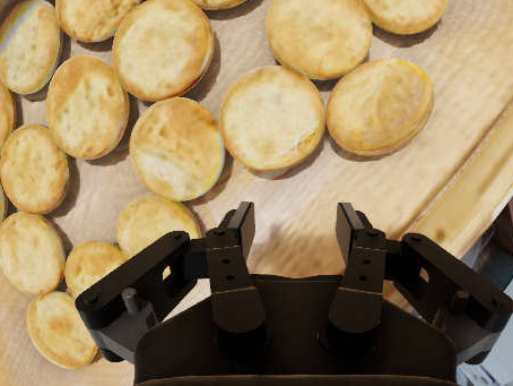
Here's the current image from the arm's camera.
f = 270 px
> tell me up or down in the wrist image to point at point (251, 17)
up
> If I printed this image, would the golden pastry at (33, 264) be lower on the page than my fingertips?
yes
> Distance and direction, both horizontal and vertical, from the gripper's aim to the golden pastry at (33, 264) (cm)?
28.0 cm left and 7.9 cm down
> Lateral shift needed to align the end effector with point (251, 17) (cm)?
4.2 cm left
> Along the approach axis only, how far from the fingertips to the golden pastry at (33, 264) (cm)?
0.5 cm
